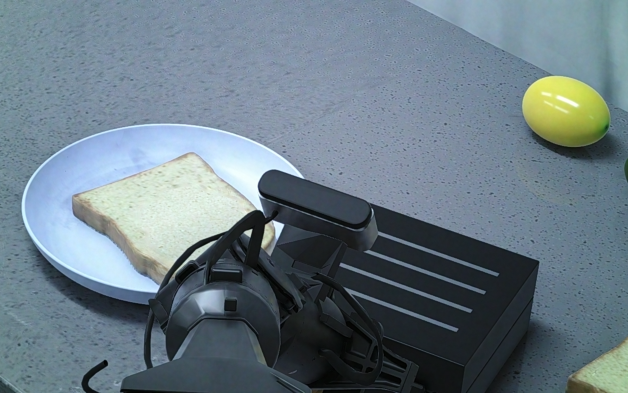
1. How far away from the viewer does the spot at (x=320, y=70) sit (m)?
1.61
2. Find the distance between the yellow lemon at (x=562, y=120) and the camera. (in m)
1.50
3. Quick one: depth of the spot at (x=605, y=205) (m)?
1.47
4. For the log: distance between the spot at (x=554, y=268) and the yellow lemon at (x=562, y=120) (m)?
0.16
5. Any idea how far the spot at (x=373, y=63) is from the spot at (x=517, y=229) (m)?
0.27
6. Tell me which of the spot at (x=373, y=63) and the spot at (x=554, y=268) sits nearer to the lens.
spot at (x=554, y=268)
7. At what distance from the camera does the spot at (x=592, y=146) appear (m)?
1.54
